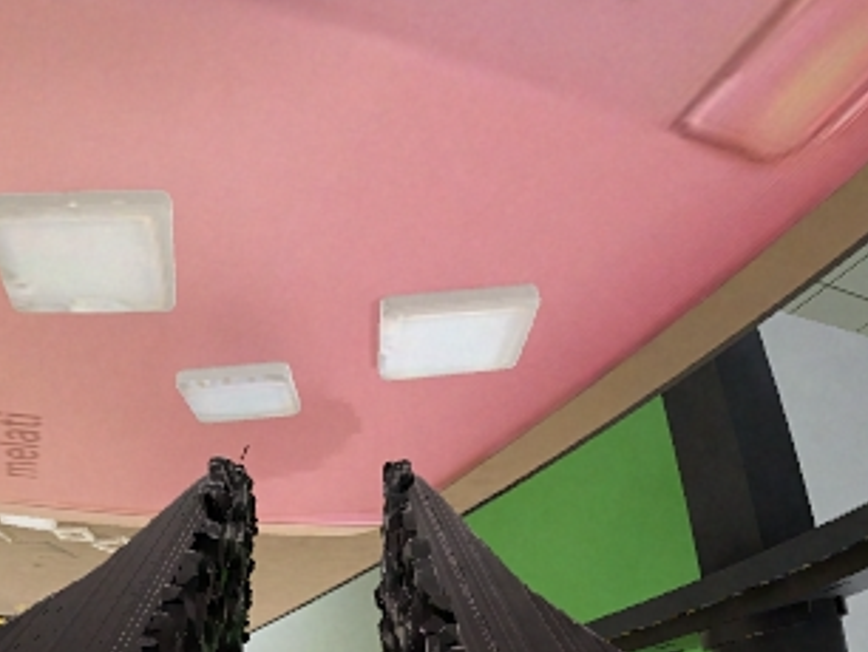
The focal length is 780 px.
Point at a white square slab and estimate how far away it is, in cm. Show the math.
Position in the image: (279, 392)
Edges: (184, 397), (294, 388)
Size in pixels = sqrt((294 - 184)^2 + (397 - 388)^2) = 110 px
Real size ≈ 1.2 cm
Distance from the camera = focal length * real size / size in pixels = 780 * 1.2 / 110 = 8.5 cm
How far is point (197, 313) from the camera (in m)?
0.075
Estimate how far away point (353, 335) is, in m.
0.082
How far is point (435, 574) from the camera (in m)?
0.063
